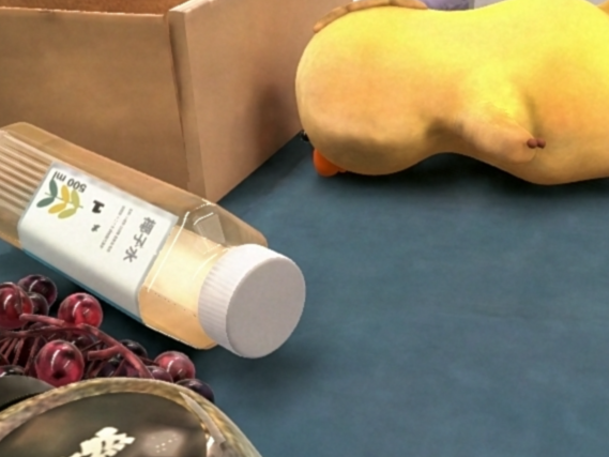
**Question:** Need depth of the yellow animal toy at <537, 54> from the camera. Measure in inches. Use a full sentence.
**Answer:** The camera's distance to the yellow animal toy at <537, 54> comes out to 18.9 inches.

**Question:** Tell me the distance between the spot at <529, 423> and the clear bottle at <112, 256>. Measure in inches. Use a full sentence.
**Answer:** Measured point to point, the spot at <529, 423> and the clear bottle at <112, 256> are 7.0 inches apart.

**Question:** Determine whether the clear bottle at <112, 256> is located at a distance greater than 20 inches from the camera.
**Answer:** no

